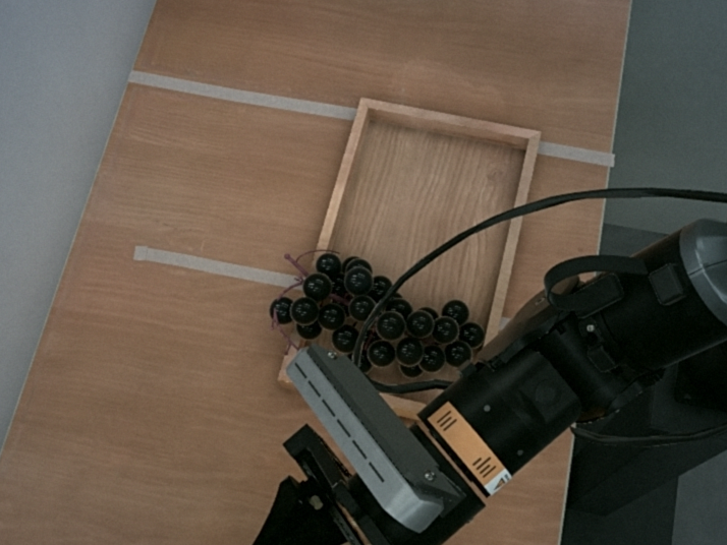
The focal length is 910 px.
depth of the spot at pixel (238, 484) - 71.1 cm.
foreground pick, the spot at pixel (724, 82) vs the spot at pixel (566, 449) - The spot at pixel (566, 449).
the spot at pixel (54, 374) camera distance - 75.2 cm.
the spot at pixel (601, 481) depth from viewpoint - 111.3 cm.
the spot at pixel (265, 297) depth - 76.5 cm.
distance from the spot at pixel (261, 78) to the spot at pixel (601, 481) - 64.3 cm.
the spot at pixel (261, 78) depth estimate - 84.1 cm.
